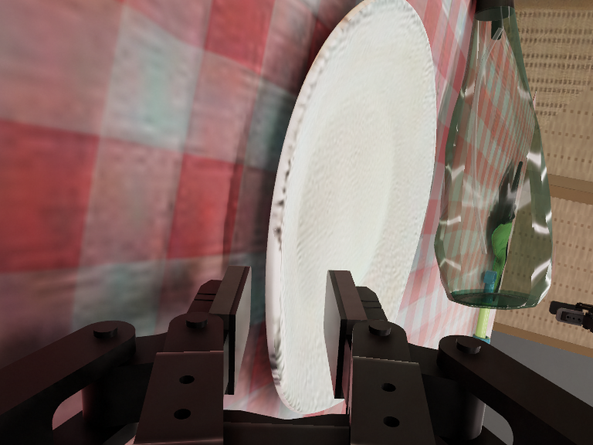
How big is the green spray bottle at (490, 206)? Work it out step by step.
Actual span ≈ 23.2 cm
Edges: (471, 25), (501, 309)
Span in pixels = sqrt((501 - 471)^2 + (309 - 25)^2) = 286 px
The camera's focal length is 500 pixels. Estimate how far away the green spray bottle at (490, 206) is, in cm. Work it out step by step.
Depth = focal length * actual span / span in pixels = 500 * 23.2 / 286 = 40.6 cm
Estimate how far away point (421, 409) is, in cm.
7.9
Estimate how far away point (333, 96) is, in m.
0.209
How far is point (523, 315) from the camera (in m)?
1.599
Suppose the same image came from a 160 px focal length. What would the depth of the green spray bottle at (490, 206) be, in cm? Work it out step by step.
Depth = focal length * actual span / span in pixels = 160 * 23.2 / 286 = 13.0 cm
